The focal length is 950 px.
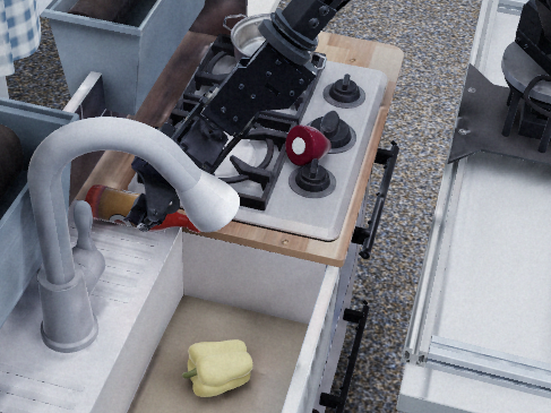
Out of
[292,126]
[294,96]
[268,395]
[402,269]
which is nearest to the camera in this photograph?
[294,96]

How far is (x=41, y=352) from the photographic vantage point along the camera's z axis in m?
0.809

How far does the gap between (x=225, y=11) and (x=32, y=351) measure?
0.519 metres

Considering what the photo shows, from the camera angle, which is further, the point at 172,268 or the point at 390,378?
the point at 390,378

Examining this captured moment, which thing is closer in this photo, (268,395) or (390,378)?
(268,395)

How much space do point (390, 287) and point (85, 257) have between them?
2.881 ft

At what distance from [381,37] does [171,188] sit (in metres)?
1.418

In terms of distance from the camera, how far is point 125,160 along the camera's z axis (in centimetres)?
99.8

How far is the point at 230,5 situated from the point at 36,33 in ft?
1.399

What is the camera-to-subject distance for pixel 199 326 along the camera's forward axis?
96.7 cm

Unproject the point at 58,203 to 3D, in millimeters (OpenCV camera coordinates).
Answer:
(-162, -3, 709)

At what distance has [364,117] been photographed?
105.6cm

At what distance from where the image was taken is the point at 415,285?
1.615 meters

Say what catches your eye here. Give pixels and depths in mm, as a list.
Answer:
- faucet [206, 213]: 709 mm
- tap lever [91, 258]: 813 mm
- stove knob [308, 181]: 954 mm
- yellow fruit [216, 361]: 873 mm

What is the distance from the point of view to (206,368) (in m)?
0.866

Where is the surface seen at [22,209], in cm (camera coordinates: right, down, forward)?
(-19.3, 0.3, 72.7)

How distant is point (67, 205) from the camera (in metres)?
0.841

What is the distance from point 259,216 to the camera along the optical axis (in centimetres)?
93.2
